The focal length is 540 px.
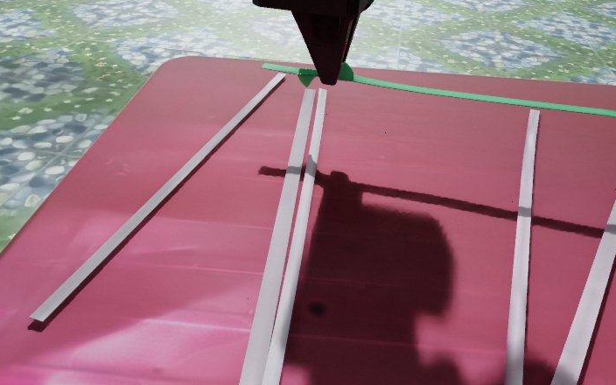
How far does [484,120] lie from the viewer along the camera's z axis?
463 mm

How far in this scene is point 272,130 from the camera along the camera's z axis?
16.96 inches

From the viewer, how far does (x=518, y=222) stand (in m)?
0.336

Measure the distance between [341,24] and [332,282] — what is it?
17.9 centimetres

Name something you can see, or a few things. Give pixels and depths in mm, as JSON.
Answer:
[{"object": "green strip", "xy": [346, 70], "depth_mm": 401}, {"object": "white strip", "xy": [589, 302], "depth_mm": 280}]

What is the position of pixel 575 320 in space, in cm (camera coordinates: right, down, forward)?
(13.4, 6.4, 26.9)

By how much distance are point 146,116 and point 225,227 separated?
166 mm

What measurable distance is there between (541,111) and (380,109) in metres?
0.147

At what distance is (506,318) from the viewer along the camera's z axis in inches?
10.68

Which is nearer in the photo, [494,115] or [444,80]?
[494,115]

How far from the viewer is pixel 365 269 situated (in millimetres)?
299

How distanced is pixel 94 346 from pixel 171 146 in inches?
7.37

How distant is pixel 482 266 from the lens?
0.998 ft

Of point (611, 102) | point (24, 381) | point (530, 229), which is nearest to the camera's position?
point (24, 381)

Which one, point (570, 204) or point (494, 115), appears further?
point (494, 115)

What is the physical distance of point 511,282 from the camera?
0.294 metres

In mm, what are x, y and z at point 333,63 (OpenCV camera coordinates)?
(19, -93, 390)

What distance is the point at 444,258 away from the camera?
30.9cm
